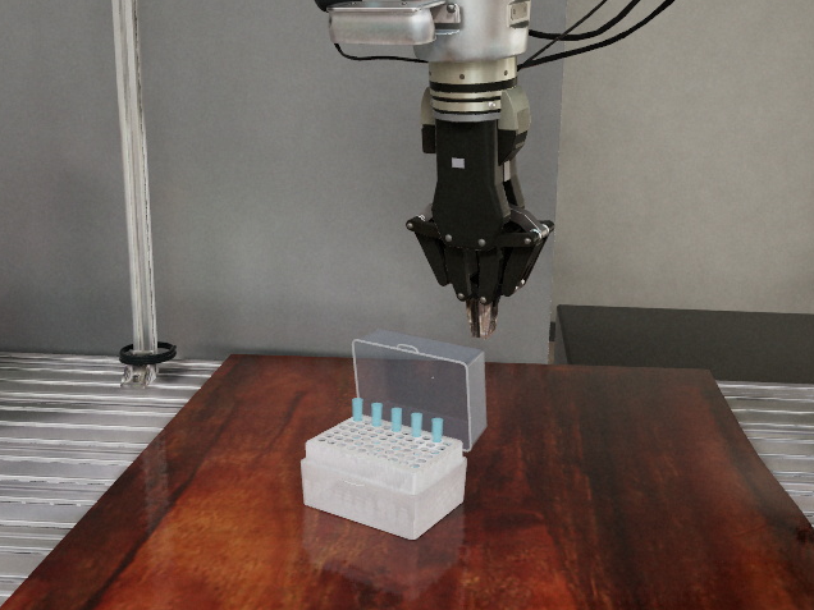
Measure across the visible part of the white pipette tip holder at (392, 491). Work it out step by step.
Real span: about 16.8 cm
Edges: (367, 525), (427, 339)
Apparent span = sqrt((427 - 367)^2 + (525 - 339)^2) = 195 px
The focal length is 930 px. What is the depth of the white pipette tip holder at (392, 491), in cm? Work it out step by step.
Depth = focal length * real span / apparent span = 930 * 16.8 / 195 = 80.1 cm
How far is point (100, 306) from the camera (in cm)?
117.7
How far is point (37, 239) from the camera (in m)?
1.155
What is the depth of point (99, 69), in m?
1.099
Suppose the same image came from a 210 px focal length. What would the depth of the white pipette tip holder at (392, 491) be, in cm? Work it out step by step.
Depth = focal length * real span / apparent span = 210 * 16.8 / 195 = 18.1 cm
